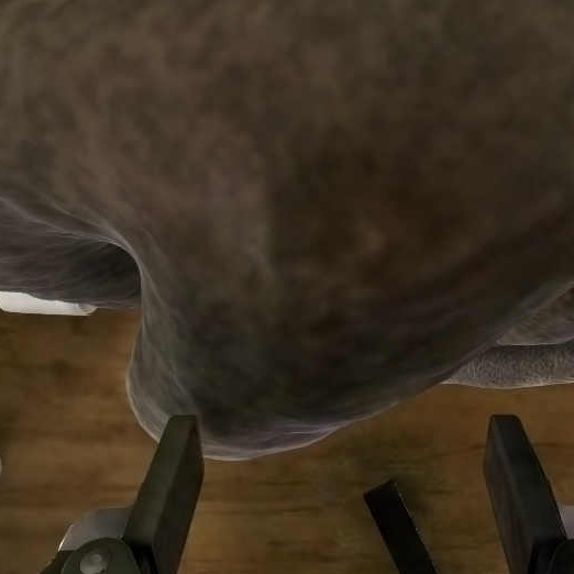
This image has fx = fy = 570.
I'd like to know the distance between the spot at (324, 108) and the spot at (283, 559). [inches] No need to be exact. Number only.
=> 51
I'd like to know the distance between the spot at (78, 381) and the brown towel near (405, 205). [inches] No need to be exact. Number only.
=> 51
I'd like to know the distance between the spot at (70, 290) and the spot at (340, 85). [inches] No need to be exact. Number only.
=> 7
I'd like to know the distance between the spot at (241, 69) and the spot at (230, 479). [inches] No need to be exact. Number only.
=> 49
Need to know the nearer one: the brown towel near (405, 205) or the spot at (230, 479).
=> brown towel near (405, 205)
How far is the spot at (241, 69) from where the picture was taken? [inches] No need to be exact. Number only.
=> 3
